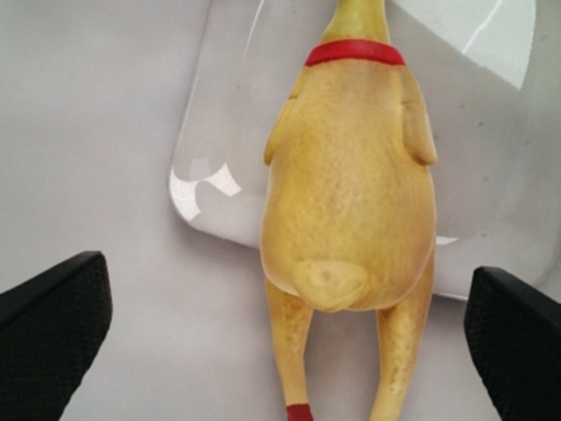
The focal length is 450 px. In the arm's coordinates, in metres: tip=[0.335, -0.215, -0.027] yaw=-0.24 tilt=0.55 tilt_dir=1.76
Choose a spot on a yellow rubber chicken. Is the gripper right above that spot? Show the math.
Yellow rubber chicken: at (370, 198)
Where the gripper would land: (326, 276)
Gap right in the picture ≈ 0.016 m
Gap up in the picture ≈ 0.033 m
Picture right, in the arm's axes = (cos(yaw), sin(yaw)) = (cos(-0.24), sin(-0.24)) = (0.971, -0.238)
Picture up, in the arm's axes = (-sin(yaw), cos(yaw)) = (0.238, 0.971)
Move = gap right × picture right + gap up × picture up = 0.016 × (0.971, -0.238) + 0.033 × (0.238, 0.971) = (0.023, 0.028) m
Target = tip + move = (0.335, -0.215) + (0.023, 0.028) = (0.358, -0.187) m
Distance to move = √(0.023² + 0.028²) = 0.036 m
Lined up (within 0.02 m)? 0.036 ≥ 0.02, so no
